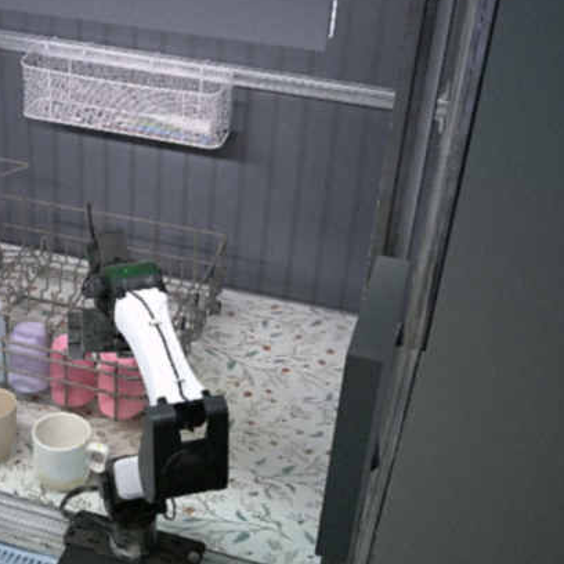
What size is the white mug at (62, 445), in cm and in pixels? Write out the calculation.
True size ≈ 11.7 cm
Opposite edges: (44, 417), (85, 480)
Size in the image = √((85 - 44)² + (480 - 417)²) = 75 px
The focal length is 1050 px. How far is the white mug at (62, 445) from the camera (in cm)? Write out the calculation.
Distance = focal length · true size / size in the image = 1050 · 11.7 / 75 = 163.8 cm
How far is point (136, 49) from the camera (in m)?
1.993
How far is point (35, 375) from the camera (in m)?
1.728
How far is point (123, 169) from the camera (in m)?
2.142
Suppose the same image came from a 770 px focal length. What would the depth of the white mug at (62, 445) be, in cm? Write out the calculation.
Distance = focal length · true size / size in the image = 770 · 11.7 / 75 = 120.1 cm
